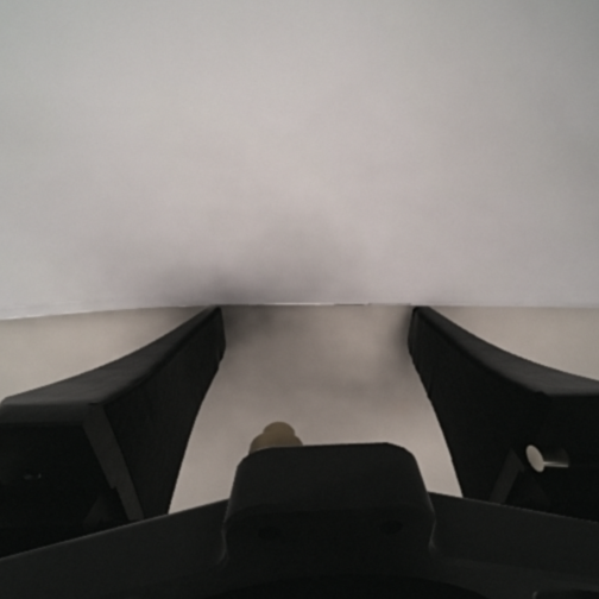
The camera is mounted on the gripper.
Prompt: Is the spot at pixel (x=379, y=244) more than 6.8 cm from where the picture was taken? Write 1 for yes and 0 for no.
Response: 1

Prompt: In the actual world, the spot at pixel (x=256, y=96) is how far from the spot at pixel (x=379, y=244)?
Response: about 6.4 cm

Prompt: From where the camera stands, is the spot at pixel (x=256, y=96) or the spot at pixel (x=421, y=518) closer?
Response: the spot at pixel (x=421, y=518)

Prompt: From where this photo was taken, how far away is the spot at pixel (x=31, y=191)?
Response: about 9.5 cm

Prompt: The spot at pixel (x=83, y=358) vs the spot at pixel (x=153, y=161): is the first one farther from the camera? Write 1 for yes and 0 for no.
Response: 1

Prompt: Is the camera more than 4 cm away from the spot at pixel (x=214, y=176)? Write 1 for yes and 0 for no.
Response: 1

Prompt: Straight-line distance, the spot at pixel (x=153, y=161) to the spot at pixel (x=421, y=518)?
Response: about 10.9 cm

